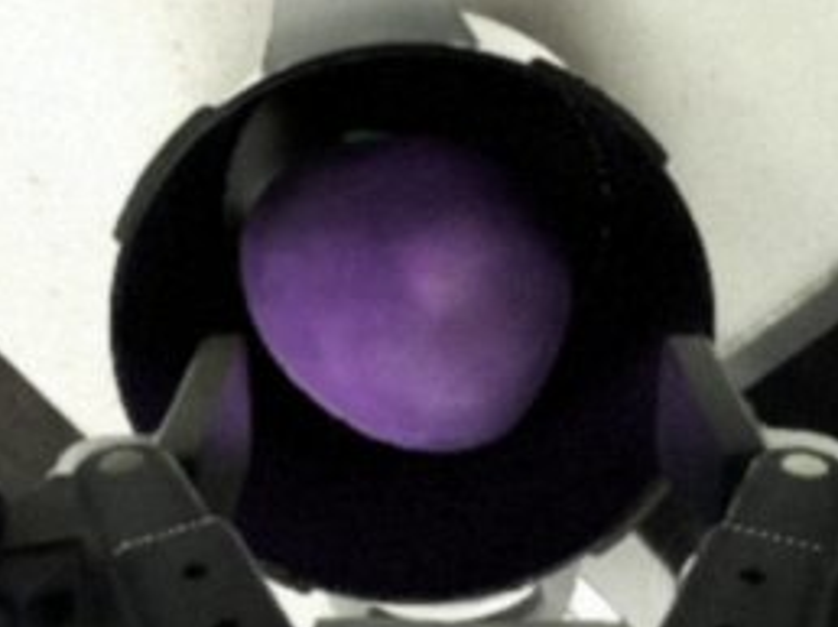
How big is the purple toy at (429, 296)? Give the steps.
Actual span ≈ 7.5 cm
Edge pixels: (252, 208), (555, 359)
Span in pixels = sqrt((555 - 252)^2 + (359 - 208)^2) = 339 px
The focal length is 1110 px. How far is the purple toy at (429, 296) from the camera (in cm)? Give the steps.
Distance from the camera = focal length * actual span / span in pixels = 1110 * 7.5 / 339 = 24.6 cm
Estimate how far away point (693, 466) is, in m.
0.151
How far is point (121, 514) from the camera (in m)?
0.117
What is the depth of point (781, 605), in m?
0.097
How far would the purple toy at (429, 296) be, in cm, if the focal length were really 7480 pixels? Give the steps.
Distance from the camera = focal length * actual span / span in pixels = 7480 * 7.5 / 339 = 165.5 cm
